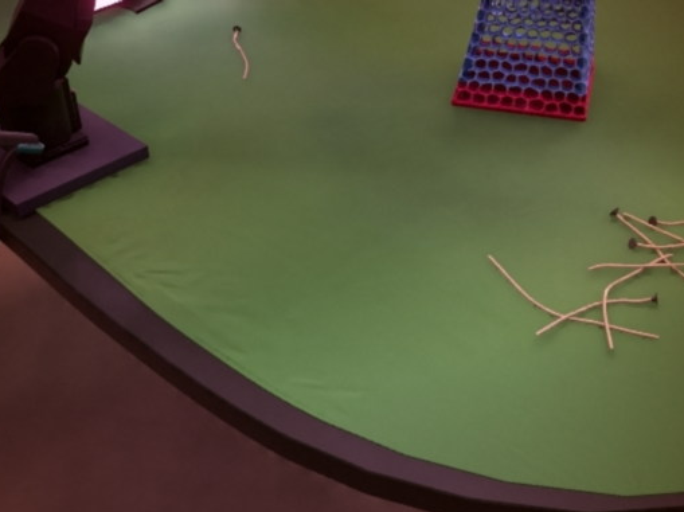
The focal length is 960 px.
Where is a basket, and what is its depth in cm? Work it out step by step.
Pixel: (499, 89)
Edges: (467, 46), (592, 61)
Size in pixels = sqrt((592 - 467)**2 + (61 - 46)**2) = 126 px
Actual size ~ 12.6 cm
Distance = focal length * actual size / size in pixels = 960 * 12.6 / 126 = 96.0 cm
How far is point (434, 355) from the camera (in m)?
0.700
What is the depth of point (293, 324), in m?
0.728
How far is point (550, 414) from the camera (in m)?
0.653
